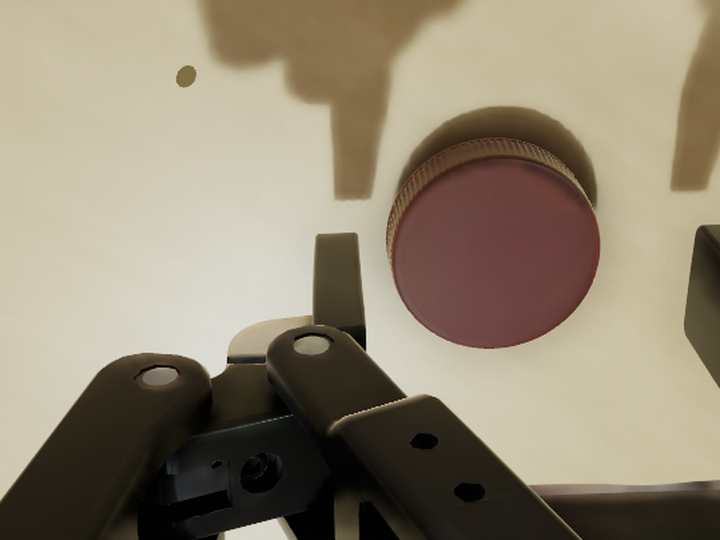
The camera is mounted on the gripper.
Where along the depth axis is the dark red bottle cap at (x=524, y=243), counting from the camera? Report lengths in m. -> 0.183
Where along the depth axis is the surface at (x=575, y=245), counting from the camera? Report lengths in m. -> 0.183
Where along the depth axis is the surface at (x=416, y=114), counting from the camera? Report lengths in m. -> 0.183
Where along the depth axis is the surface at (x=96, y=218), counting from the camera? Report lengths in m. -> 0.190
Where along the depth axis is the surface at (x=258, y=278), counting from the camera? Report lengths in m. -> 0.197
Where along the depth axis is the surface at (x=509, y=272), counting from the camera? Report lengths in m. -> 0.185
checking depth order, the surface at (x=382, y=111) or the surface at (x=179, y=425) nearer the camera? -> surface at (x=179, y=425)
